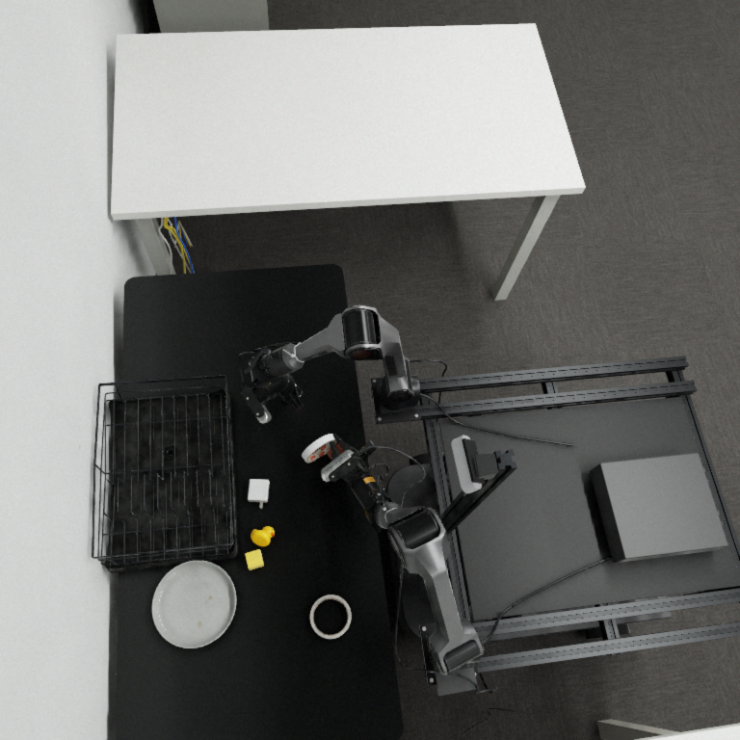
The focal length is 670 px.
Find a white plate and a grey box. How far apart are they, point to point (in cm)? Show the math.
White plate: at (188, 617), depth: about 150.0 cm
Grey box: at (685, 510), depth: about 160.7 cm
Gap across the image: about 117.8 cm
Depth gap = 160.7 - 150.0 = 10.7 cm
Straight-line distance = sqrt(gap across the image^2 + depth gap^2) = sqrt(117.8^2 + 10.7^2) = 118.3 cm
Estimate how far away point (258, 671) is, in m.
1.472
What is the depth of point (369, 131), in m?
2.076
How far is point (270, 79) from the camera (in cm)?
213.1
